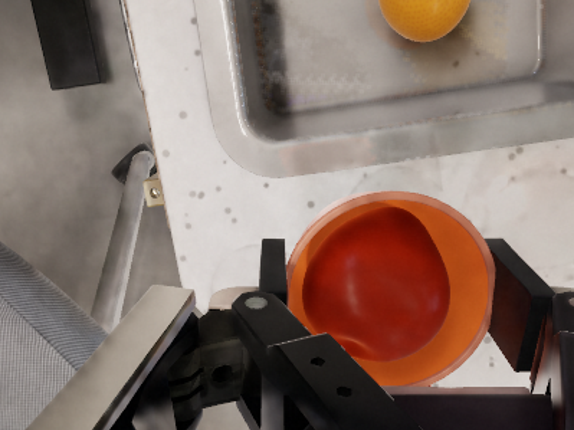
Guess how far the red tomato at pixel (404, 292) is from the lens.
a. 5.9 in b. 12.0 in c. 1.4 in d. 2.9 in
a
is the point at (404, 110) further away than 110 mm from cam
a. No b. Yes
b
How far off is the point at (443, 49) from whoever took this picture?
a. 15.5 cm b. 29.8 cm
b
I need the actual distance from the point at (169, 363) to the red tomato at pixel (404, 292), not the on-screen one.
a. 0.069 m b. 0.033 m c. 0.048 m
a
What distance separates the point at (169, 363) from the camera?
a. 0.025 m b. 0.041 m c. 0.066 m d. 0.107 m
d
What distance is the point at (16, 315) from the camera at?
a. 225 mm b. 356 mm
b
